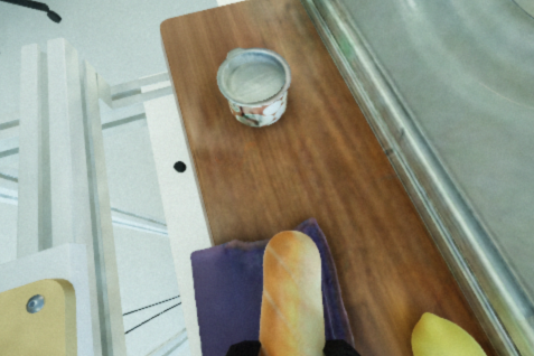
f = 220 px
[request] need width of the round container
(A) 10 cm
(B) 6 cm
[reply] (B)
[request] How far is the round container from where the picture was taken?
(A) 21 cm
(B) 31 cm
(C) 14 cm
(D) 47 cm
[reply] (A)
